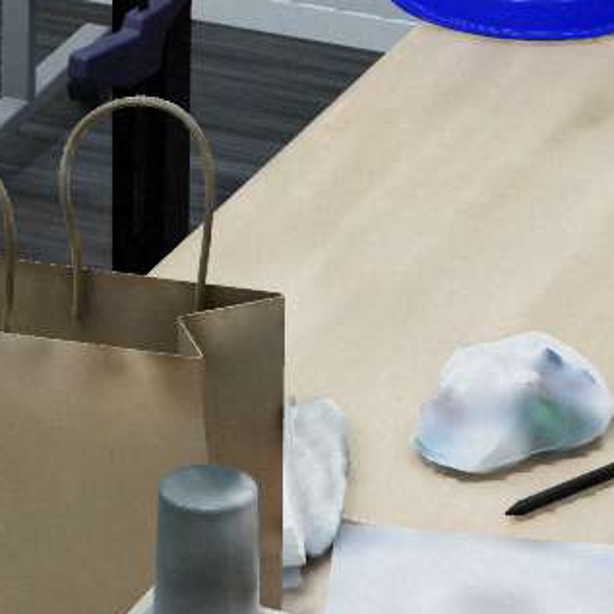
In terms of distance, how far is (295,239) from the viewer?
8.730 ft

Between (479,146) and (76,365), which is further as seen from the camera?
(479,146)

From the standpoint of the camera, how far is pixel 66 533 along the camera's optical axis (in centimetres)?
195.3

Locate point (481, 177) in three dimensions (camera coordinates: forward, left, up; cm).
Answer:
(275.7, -11.7, 8.7)

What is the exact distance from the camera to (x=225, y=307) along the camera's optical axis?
6.520 ft

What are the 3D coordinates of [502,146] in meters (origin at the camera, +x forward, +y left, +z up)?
(2.805, -0.134, 0.110)

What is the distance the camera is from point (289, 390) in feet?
8.09

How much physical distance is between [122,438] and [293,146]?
2.904 ft

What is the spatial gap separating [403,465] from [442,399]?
0.152 ft

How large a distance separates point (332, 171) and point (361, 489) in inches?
17.71

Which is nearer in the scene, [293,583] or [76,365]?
[76,365]

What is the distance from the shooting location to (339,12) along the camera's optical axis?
490.2 cm

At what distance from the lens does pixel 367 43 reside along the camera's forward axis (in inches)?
193.15

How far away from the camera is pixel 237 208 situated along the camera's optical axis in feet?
8.87

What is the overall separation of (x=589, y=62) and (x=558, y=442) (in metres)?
0.61

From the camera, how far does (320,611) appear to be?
2.23 m
